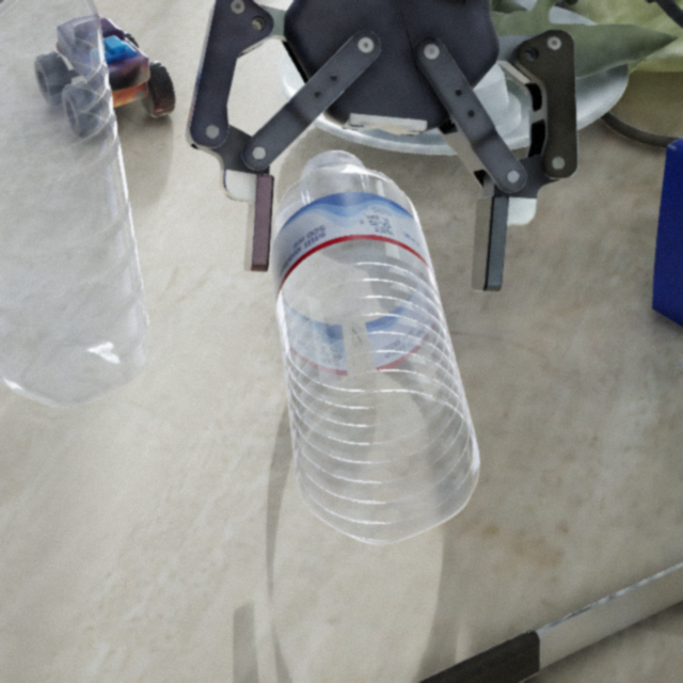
Question: For this image, determine the depth of the clear plastic bottle near <356, 371>. Measure in inches. Roughly is fine.
Answer: 21 in

Question: How far is the point at <426, 36> from me, looking through this camera? Measure in inches. Roughly is fine.
Answer: 24 in

Question: Which lies at the greater depth: the point at <149, 101> or the point at <433, 123>?
Answer: the point at <149, 101>

Question: Who is nearer to the camera, the point at <604, 95> or the point at <337, 215>?
Answer: the point at <337, 215>

Question: Depth to the point at <217, 151>, please. Measure in inches. Roughly is fine.
Answer: 24 in

Question: Next, the distance between the point at <337, 215> and the clear plastic bottle near <356, 371>. Measure in inches. Roughly is fine.
Answer: 4 in

Question: Measure the straight-line distance from the point at <426, 36> to the point at <256, 156>. Measure in inches. Roughly is fine.
Answer: 3 in

Question: Tell me if the point at <256, 156> is beyond 40 in from the camera. Yes or no?
Answer: no

